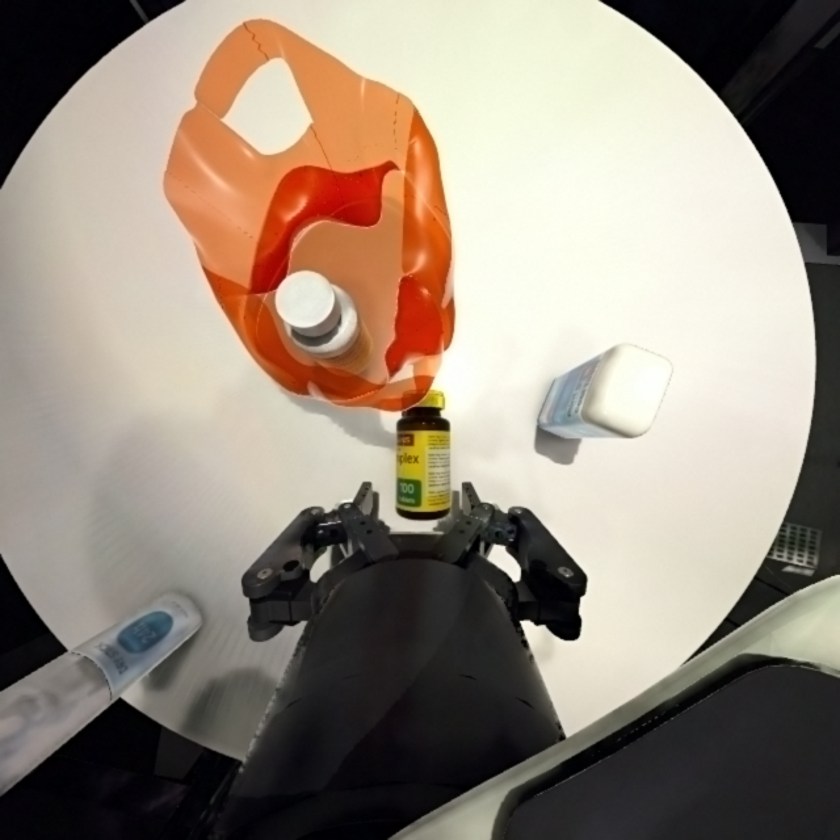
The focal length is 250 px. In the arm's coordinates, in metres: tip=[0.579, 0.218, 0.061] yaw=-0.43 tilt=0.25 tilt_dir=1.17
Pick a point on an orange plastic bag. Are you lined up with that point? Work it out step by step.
Orange plastic bag: at (373, 214)
Going straight down, the gripper lands at: (418, 481)
Error right in the image ≈ -0.038 m
Error up in the image ≈ 0.240 m
Image right, in the arm's axes = (cos(yaw), sin(yaw)) = (cos(-0.43), sin(-0.43)) = (0.909, -0.417)
Image up, in the arm's axes = (-sin(yaw), cos(yaw)) = (0.417, 0.909)
Move = error right × image right + error up × image up = -0.038 × (0.909, -0.417) + 0.240 × (0.417, 0.909) = (0.066, 0.234) m
Goal = tip + move = (0.579, 0.218) + (0.066, 0.234) = (0.645, 0.452) m
Length of the move = √(0.066² + 0.234²) = 0.243 m
Lined up (within 0.02 m)? 0.243 ≥ 0.02, so no
